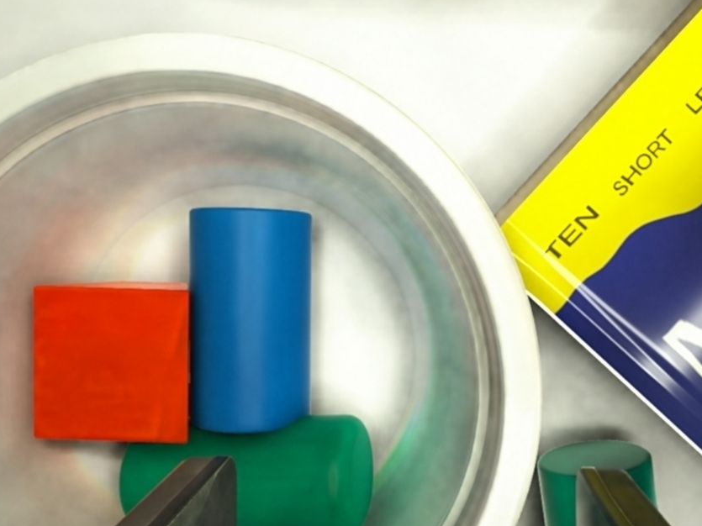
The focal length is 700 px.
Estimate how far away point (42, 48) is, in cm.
20.7
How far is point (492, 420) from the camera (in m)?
0.157
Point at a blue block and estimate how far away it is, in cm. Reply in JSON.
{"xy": [234, 280], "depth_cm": 17.5}
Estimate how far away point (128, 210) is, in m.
0.199
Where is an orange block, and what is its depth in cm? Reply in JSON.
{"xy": [87, 375], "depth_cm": 18.0}
